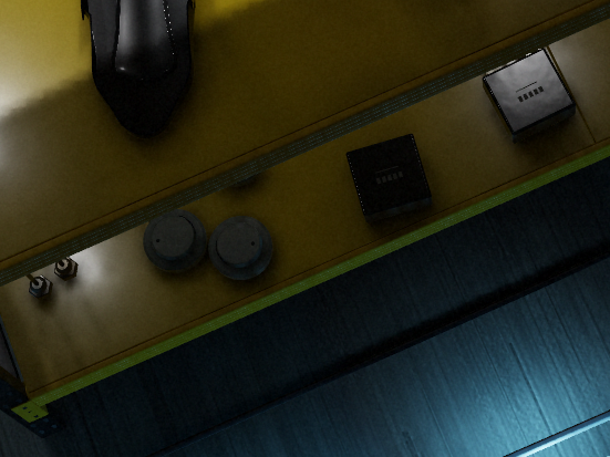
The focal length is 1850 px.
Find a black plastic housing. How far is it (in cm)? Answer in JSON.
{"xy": [156, 27], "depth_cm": 236.4}
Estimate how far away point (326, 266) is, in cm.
279.7
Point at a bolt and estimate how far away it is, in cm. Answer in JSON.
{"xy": [41, 289], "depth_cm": 282.3}
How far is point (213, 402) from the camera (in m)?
2.990
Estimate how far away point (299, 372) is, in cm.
298.4
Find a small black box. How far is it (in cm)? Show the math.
Pixel: (509, 91)
Edges: (512, 62), (545, 128)
Apparent span = √((545 - 512)² + (128 - 62)²) = 74 px
Real span ≈ 11.2 cm
Depth = focal length × real span / apparent span = 1850 × 11.2 / 74 = 280.0 cm
